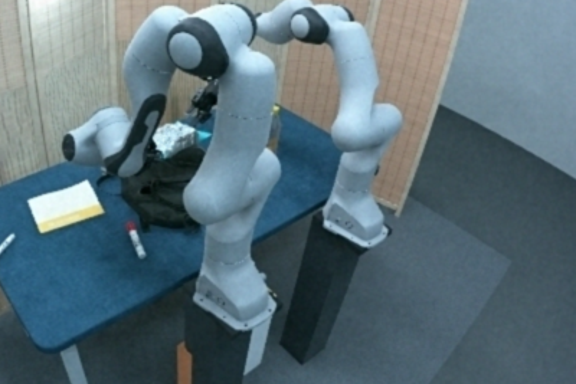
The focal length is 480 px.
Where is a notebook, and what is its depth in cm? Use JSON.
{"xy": [81, 200], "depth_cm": 146.0}
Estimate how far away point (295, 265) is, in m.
2.35
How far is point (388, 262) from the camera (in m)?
2.41
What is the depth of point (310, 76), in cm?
237.1
